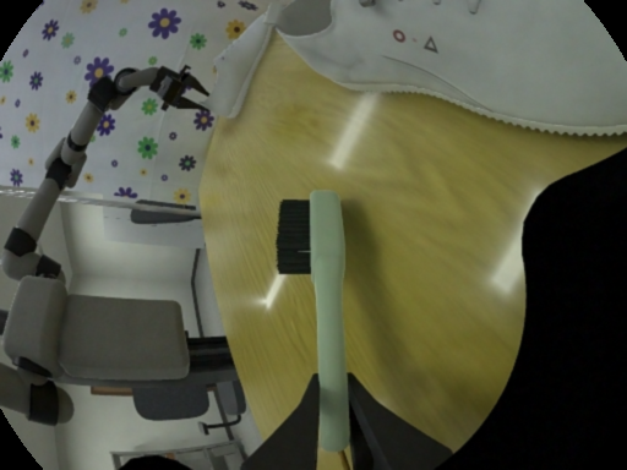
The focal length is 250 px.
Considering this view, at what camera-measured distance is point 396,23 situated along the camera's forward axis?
0.264 feet

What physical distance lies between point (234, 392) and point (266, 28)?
154.2 centimetres

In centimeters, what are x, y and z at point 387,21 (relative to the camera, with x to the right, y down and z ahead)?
(3.5, -10.1, 8.2)

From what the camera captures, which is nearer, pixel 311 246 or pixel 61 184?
pixel 311 246

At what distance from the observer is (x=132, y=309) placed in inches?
15.87

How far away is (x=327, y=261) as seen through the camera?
5.19 inches

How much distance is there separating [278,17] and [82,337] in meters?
0.560

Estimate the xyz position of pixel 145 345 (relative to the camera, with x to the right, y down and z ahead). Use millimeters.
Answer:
(-320, 210, 359)

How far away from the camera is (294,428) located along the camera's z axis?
2.46 inches

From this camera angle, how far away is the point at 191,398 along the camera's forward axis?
1.288 metres

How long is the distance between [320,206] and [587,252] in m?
0.141

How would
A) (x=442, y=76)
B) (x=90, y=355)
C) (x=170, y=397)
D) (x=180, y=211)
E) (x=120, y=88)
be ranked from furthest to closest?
(x=170, y=397)
(x=180, y=211)
(x=120, y=88)
(x=90, y=355)
(x=442, y=76)

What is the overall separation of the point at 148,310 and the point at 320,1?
1.869 ft

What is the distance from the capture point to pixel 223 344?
58.1 centimetres

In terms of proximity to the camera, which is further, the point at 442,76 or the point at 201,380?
the point at 201,380

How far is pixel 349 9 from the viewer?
0.282 ft

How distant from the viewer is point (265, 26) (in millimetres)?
365
